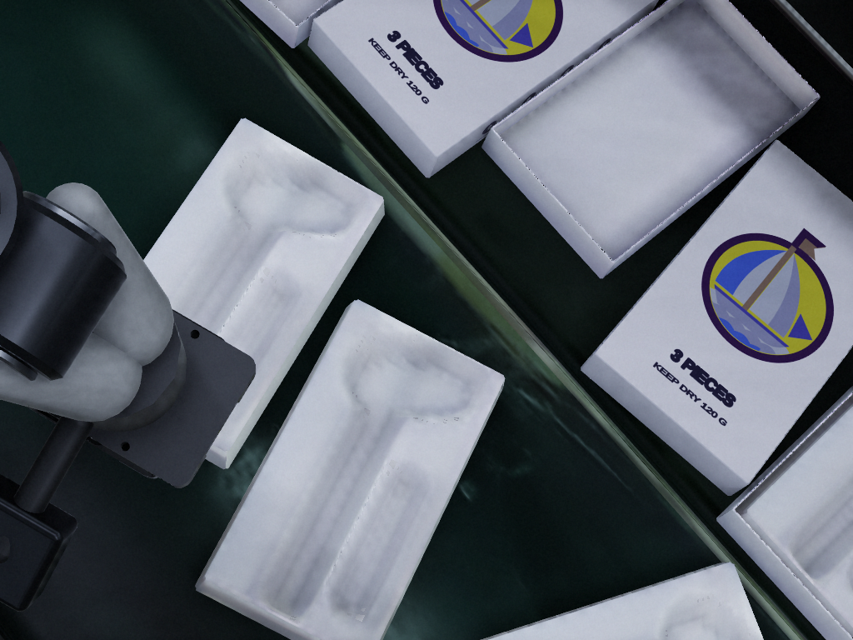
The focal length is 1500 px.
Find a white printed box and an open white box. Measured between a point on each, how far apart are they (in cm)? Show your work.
White printed box: pixel (759, 287), depth ≈ 86.0 cm
Open white box: pixel (571, 141), depth ≈ 90.1 cm
Difference in the image plane ≈ 13.7 cm
Depth difference = 90.1 - 86.0 = 4.1 cm
Straight-line distance = √(difference in the image plane² + depth difference²) = √(13.7² + 4.1²) = 14.3 cm
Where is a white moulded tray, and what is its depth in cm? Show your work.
Position in the image: (334, 526)
Edge pixels: (278, 632), (432, 337)
Size in pixels = √((432 - 278)² + (632 - 337)²) = 333 px
True size ≈ 18.3 cm
Depth = focal length · true size / size in pixels = 1500 · 18.3 / 333 = 82.4 cm
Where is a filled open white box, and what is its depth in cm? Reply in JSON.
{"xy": [827, 632], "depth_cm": 81.3}
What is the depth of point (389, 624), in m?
0.785
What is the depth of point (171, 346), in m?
0.608
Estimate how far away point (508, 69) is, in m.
0.880
